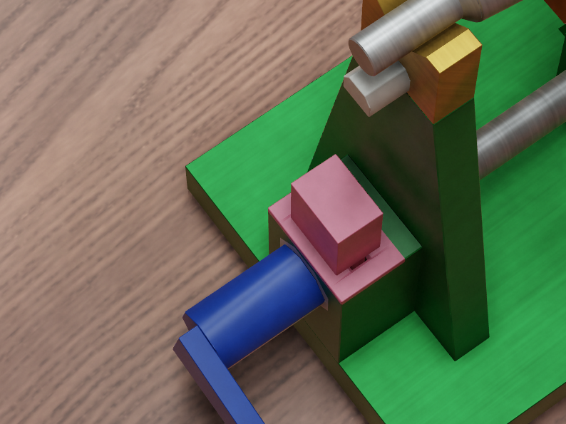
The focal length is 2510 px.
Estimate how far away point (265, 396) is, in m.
0.69
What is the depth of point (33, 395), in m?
0.69
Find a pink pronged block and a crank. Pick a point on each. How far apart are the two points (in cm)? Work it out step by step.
Pink pronged block: pixel (334, 195), depth: about 61.9 cm
Crank: pixel (258, 311), depth: about 63.8 cm
Gap in the image plane: about 3.5 cm
Depth gap = 63.8 - 61.9 = 1.9 cm
Total distance = sqrt(gap in the image plane^2 + depth gap^2) = sqrt(3.5^2 + 1.9^2) = 4.0 cm
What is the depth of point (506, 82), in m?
0.71
